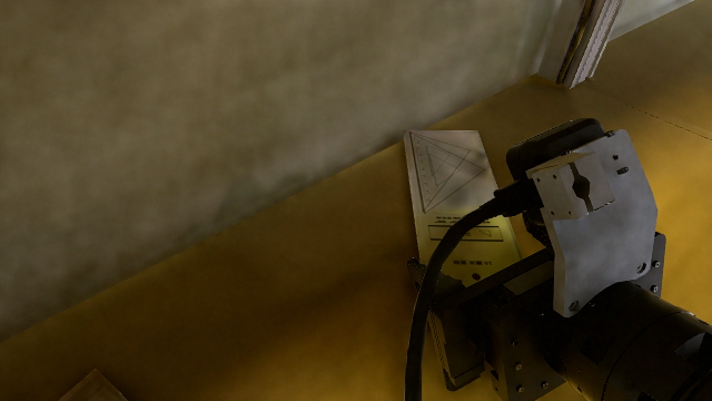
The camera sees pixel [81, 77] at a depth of 0.21m.
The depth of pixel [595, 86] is 0.48m.
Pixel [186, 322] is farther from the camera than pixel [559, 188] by 0.11m.
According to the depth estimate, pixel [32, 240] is 0.24m from the camera.
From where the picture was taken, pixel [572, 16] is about 0.44m away.
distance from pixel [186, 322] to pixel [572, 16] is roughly 0.47m
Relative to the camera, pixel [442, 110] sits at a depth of 0.45m.
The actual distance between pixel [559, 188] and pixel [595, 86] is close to 0.42m.
